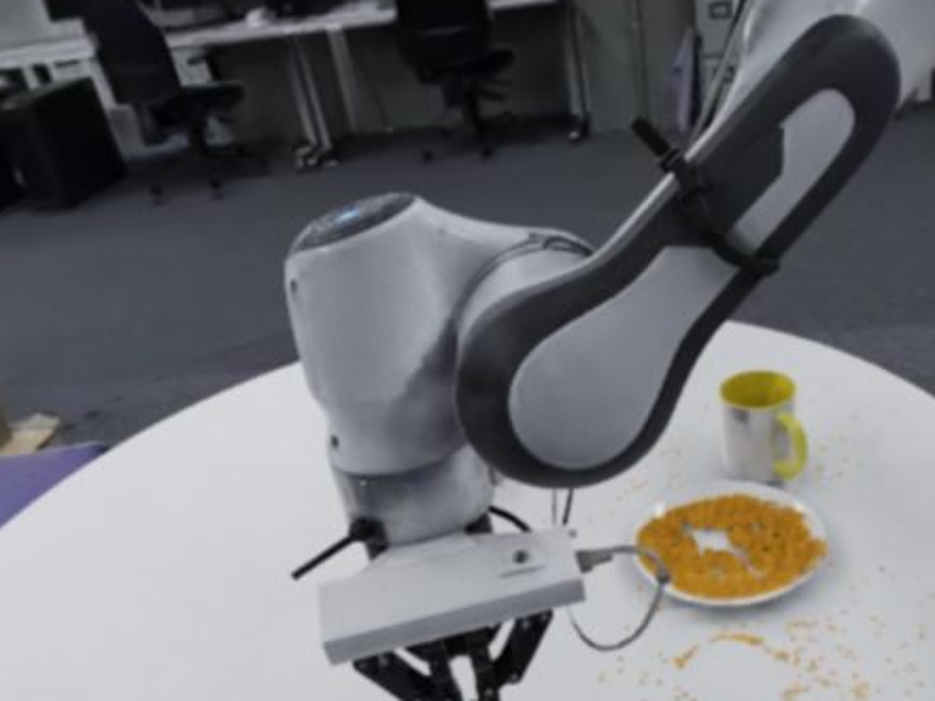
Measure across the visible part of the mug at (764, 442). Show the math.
Actual span ≈ 12.5 cm
Edges: (759, 370), (767, 481)
Span in pixels = √((767 − 759)² + (481 − 370)²) = 111 px
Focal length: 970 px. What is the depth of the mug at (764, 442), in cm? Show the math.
Distance = focal length × actual span ÷ span in pixels = 970 × 12.5 ÷ 111 = 109.2 cm
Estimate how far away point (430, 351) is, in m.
0.498
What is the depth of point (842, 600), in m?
0.895
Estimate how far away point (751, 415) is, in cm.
101.9
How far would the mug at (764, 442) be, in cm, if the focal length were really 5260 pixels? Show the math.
Distance = focal length × actual span ÷ span in pixels = 5260 × 12.5 ÷ 111 = 592.3 cm
